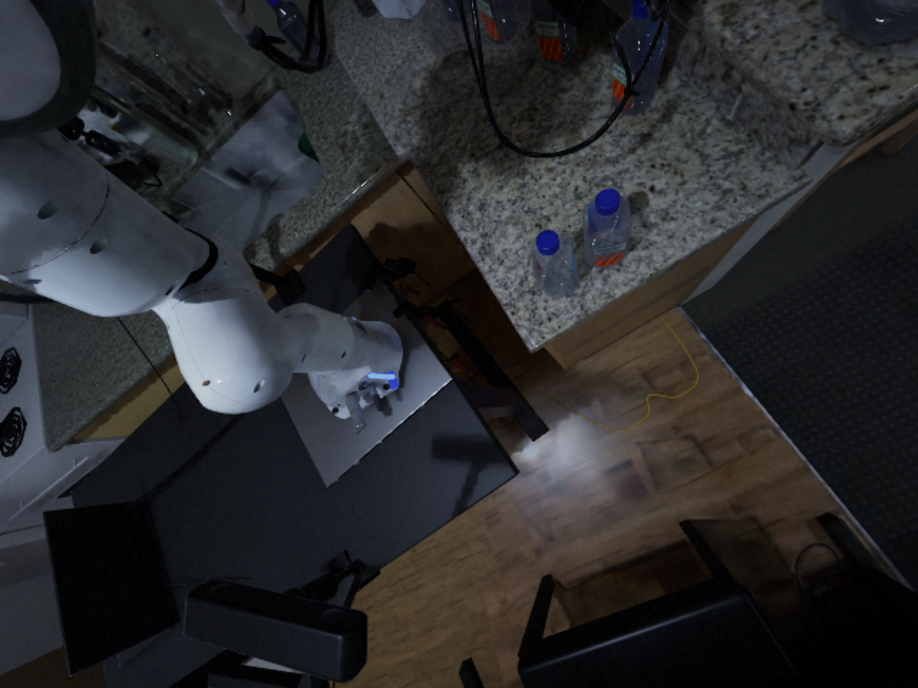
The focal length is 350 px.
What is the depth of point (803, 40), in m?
0.461
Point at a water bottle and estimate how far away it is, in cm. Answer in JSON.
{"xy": [610, 251], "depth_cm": 54.4}
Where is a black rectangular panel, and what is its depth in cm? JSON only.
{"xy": [124, 585], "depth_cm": 81.8}
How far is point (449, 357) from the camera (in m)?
1.624
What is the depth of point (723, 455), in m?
1.208
